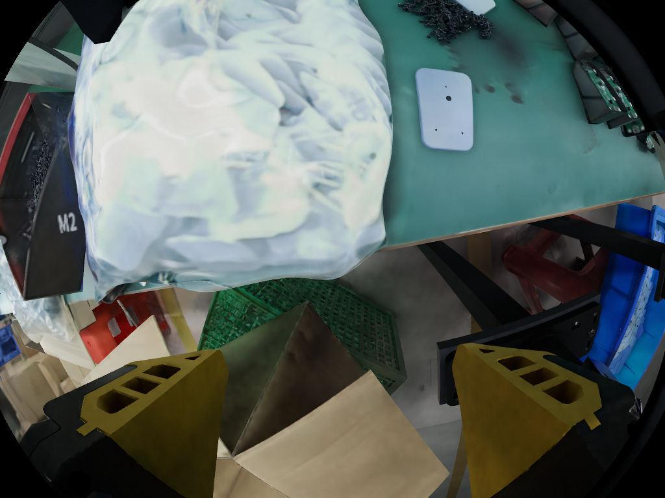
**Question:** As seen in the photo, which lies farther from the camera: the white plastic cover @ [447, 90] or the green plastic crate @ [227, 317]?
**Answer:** The green plastic crate.

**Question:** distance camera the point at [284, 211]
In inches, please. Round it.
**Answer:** 6 inches.

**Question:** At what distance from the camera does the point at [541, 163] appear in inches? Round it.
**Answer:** 7 inches.

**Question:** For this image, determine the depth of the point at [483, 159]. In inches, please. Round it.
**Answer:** 7 inches.

